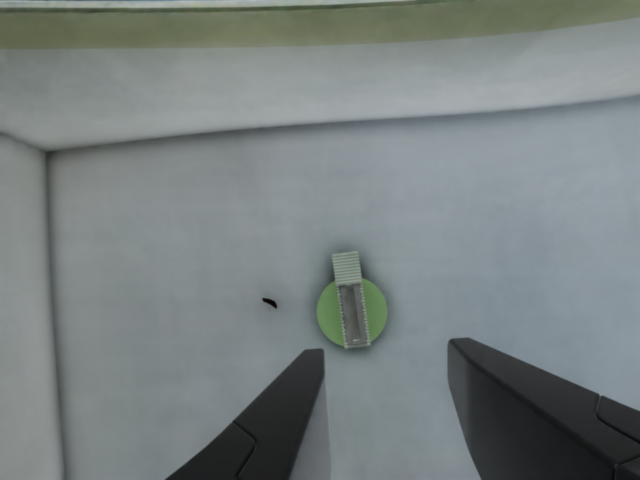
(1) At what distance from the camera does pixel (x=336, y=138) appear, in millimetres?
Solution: Estimated at 199 millimeters.
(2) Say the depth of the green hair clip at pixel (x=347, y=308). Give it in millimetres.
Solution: Estimated at 185 millimeters.
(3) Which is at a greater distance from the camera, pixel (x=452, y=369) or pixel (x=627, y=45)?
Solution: Pixel (x=627, y=45) is the more distant one.
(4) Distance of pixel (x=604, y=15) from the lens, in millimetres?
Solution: Depth: 102 millimeters.
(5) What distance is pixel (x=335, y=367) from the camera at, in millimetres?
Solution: Roughly 194 millimeters.
